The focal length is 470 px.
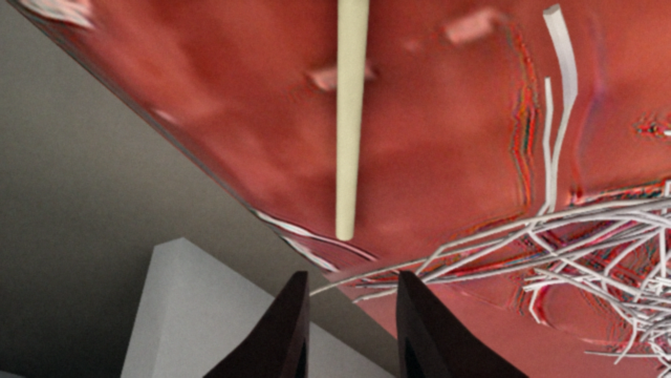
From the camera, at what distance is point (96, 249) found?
1540 mm

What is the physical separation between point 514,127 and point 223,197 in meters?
1.211

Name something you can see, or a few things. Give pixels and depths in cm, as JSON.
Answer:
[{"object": "thin white string", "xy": [568, 68], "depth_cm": 13.1}, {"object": "long thin cream rod", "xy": [347, 64], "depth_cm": 12.6}]

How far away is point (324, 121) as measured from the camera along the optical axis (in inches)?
6.04

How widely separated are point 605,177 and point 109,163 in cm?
121.3

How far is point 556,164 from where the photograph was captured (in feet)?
0.545

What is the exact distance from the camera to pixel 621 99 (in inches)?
5.76

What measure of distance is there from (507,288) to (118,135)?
3.471ft

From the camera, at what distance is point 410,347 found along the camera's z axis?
101mm

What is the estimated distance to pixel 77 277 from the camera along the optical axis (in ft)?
5.598

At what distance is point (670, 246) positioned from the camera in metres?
0.220

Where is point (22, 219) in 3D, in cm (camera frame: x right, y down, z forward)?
(-92.4, 9.1, 139.9)

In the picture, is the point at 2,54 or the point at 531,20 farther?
the point at 2,54

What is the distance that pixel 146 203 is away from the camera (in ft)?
4.363

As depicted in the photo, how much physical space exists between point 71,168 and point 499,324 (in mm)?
1200

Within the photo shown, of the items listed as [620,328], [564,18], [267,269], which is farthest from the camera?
[267,269]

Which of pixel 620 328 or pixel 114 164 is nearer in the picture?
pixel 620 328

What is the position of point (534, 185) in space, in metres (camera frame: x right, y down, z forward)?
(0.076, -0.001, 0.182)
